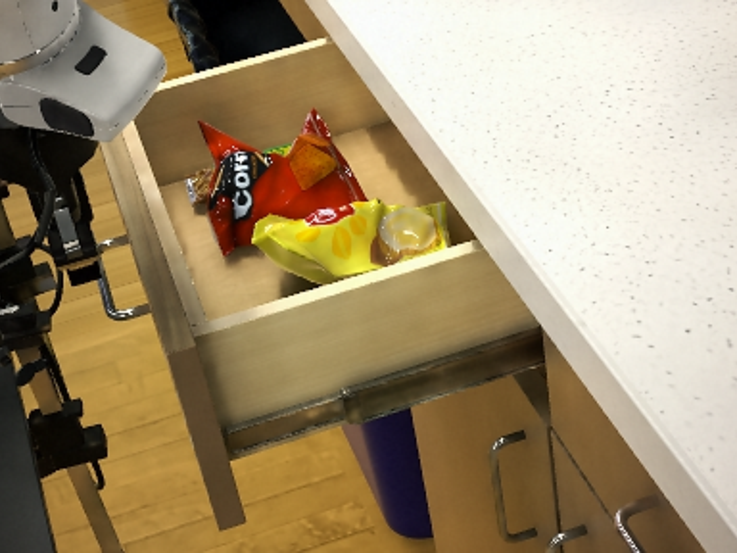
- further back: the red packet at 296,187 or pixel 71,388: Pixel 71,388.
- the red packet at 296,187 → pixel 720,120 length: 35.7 cm.
- depth separation pixel 530,413 to pixel 175,210: 18.5 cm.
- closer one (pixel 292,340, pixel 331,173): Pixel 292,340.
- depth to pixel 498,189: 85.1 cm.
